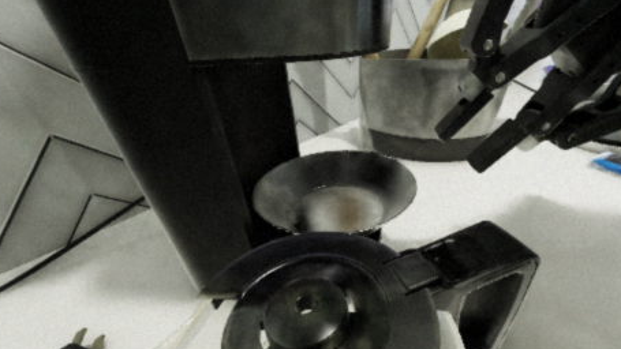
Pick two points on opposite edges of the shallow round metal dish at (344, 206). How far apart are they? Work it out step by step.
Real size ~ 12.8 cm
Opposite edges: (253, 189), (416, 195)
Apparent size = sqrt((416 - 253)**2 + (195 - 189)**2) = 163 px
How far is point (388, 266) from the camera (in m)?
0.118
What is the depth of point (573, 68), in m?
0.154
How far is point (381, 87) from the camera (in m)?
0.392
